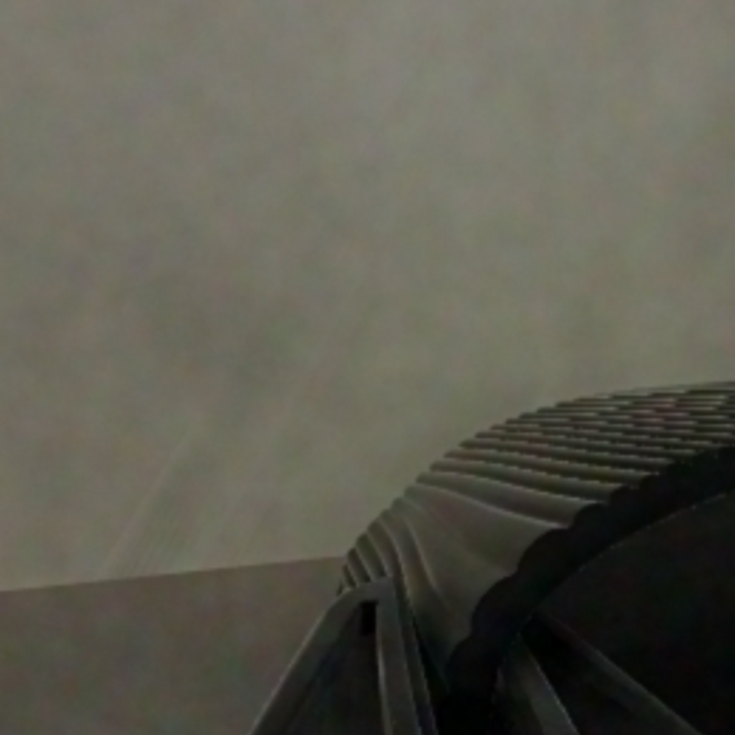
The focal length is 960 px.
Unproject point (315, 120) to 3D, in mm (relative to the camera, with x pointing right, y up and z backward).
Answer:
(-12, 52, -213)

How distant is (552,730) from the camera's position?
6.1cm

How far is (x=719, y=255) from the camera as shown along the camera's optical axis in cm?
22.8

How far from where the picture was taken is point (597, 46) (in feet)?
0.709

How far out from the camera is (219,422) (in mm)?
224

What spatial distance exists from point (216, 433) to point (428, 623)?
0.466 feet

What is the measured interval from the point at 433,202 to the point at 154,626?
11.2 centimetres

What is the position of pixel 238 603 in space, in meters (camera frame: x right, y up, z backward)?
(-0.029, -0.054, -0.210)

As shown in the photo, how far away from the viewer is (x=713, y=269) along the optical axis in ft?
0.749

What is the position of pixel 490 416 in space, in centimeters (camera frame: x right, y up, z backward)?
(2.9, -1.3, -23.0)

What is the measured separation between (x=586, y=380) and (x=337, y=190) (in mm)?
74

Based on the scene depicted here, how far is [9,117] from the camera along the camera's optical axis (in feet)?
0.677

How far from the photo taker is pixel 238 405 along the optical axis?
0.733ft

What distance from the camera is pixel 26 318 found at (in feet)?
0.704

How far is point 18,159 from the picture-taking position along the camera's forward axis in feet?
0.683
